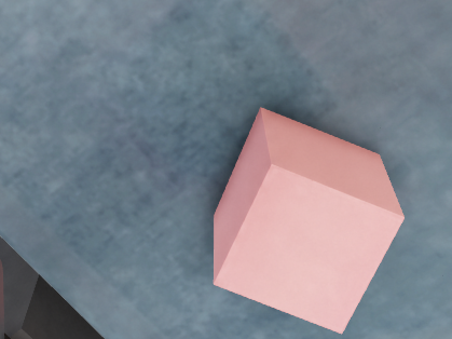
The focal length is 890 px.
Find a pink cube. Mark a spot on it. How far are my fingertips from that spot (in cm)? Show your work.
Where the fingertips would meet: pixel (245, 298), depth ~ 16.1 cm
Pink cube: pixel (317, 251), depth ~ 42.9 cm
Ahead = object depth - fingertip depth = 42.9 - 16.1 = 26.8 cm
Right of the fingertips ~ 4.6 cm
Down from the fingertips ~ 5.5 cm
Total distance = sqrt(ahead**2 + right**2 + down**2) = sqrt(26.8**2 + 4.6**2 + 5.5**2) = 27.7 cm
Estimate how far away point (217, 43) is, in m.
0.47
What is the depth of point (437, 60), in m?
0.47
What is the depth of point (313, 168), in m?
0.43
